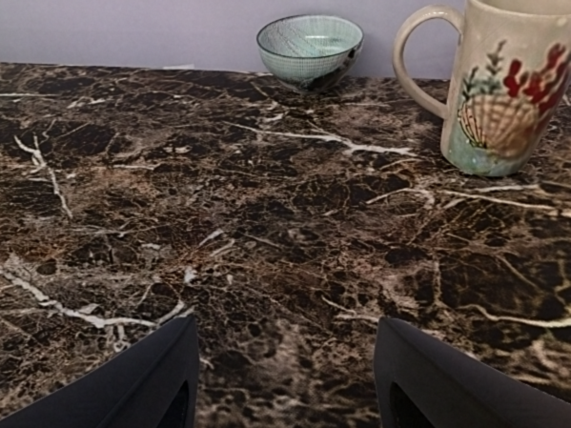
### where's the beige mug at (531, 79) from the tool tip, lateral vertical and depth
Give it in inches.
Shift 7.2 in right, 1.2 in up and 9.9 in forward.

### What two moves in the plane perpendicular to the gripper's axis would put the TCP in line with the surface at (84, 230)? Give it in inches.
The sideways and vertical offset from the gripper's axis to the surface at (84, 230) is 6.2 in left and 3.6 in down.

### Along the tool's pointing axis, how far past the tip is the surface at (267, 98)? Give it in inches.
About 17.6 in.

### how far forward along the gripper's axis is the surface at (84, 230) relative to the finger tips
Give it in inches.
10.3 in in the pointing direction.

